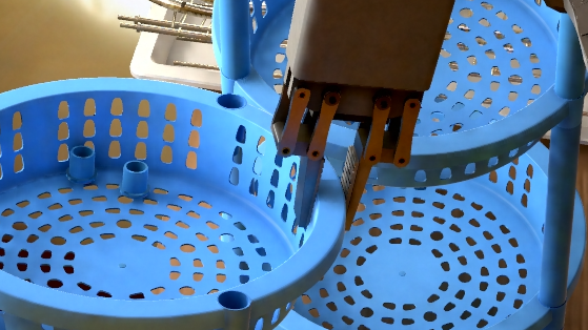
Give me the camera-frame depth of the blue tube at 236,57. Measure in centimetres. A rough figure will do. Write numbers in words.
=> two hundred seven centimetres
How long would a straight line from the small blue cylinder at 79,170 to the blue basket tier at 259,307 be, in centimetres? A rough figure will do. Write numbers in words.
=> twenty-five centimetres
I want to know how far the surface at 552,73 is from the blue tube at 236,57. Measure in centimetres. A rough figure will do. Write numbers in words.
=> twenty-six centimetres
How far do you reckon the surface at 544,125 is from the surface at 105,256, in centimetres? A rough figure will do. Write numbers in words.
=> thirty-four centimetres
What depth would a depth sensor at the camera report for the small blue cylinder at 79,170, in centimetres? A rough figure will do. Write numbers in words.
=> two hundred one centimetres
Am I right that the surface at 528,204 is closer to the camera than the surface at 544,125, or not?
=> no
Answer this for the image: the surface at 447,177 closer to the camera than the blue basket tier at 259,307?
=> no
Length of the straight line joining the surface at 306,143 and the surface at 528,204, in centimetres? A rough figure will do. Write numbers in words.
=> fifty-one centimetres
